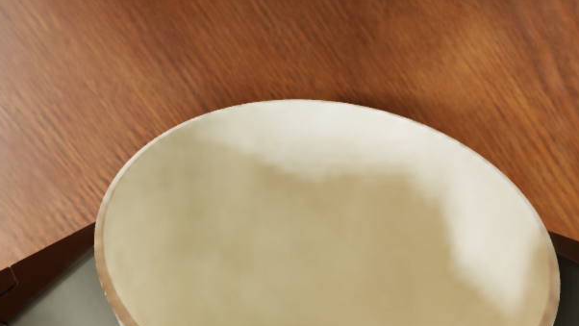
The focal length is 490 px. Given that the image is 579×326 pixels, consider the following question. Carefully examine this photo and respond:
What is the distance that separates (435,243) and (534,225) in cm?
3.1

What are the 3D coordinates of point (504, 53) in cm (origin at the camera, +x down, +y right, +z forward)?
(-3.3, 6.4, 15.2)

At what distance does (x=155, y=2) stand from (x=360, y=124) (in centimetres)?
7.1

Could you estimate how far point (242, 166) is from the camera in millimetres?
120

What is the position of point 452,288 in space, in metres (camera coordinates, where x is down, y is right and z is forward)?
(0.028, 0.035, 0.110)

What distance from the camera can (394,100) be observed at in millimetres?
150

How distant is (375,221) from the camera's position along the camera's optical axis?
0.126m

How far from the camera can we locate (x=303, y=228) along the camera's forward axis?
0.134 metres

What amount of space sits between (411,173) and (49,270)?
0.079m

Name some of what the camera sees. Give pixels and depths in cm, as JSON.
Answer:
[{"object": "white cup", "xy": [331, 322], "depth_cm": 14.7}]

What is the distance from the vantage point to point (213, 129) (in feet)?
0.361

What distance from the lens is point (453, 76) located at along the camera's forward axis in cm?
15.1

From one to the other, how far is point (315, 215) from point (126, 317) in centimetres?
7.3

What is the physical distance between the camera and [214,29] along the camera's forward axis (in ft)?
0.465

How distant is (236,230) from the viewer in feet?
0.419
